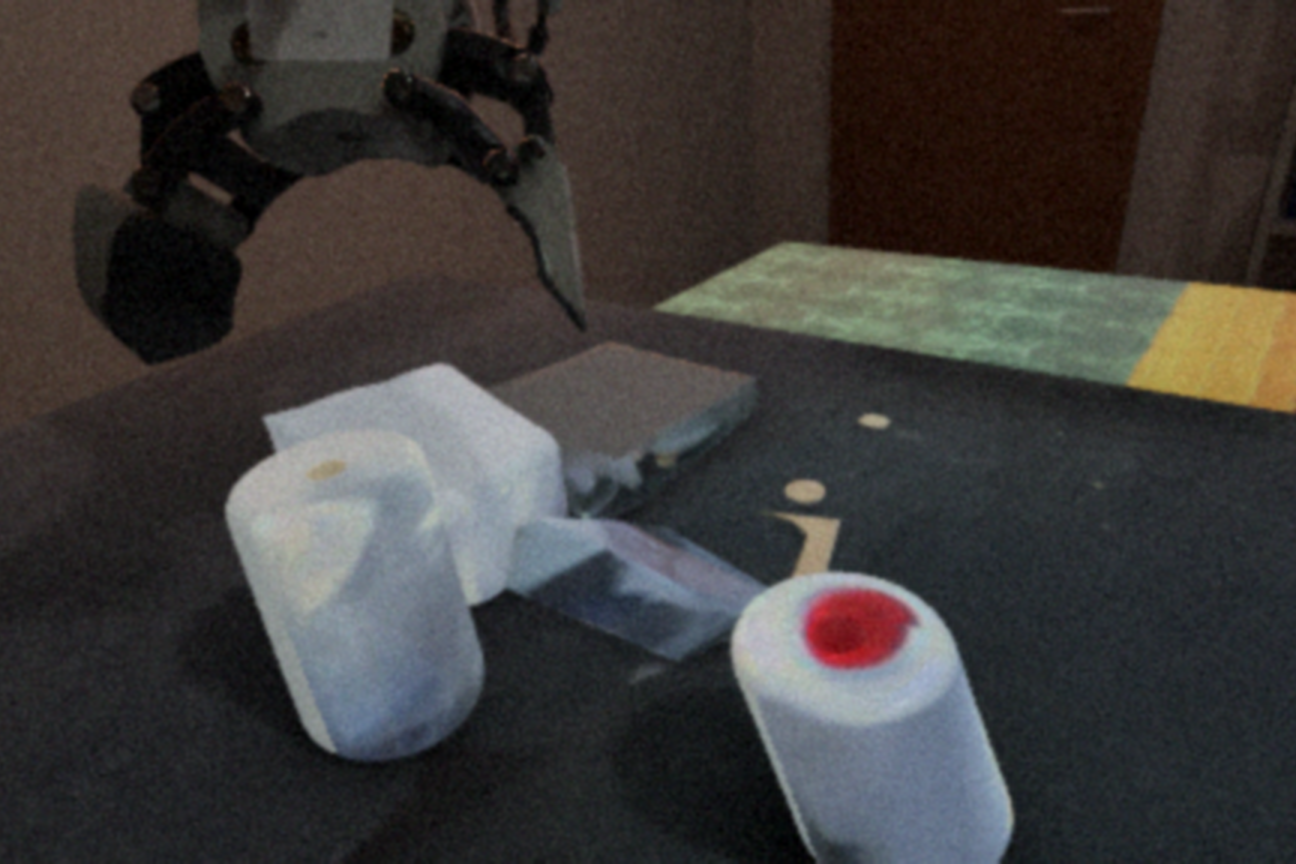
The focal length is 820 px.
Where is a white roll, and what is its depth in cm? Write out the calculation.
Pixel: (883, 703)
Edge pixels: (771, 764), (971, 693)
Size in the image = √((971 - 771)² + (764 - 693)²) = 212 px
Actual size ≈ 5.0 cm
Depth = focal length × actual size / size in the image = 820 × 5.0 / 212 = 19.3 cm
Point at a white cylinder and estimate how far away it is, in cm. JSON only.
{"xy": [334, 559], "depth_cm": 23.0}
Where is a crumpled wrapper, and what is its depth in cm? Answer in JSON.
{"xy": [637, 604], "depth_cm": 28.9}
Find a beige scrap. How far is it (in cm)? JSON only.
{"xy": [814, 529], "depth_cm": 33.6}
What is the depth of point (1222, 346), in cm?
90.3
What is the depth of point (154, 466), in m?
0.431
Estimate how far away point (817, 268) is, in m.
1.246
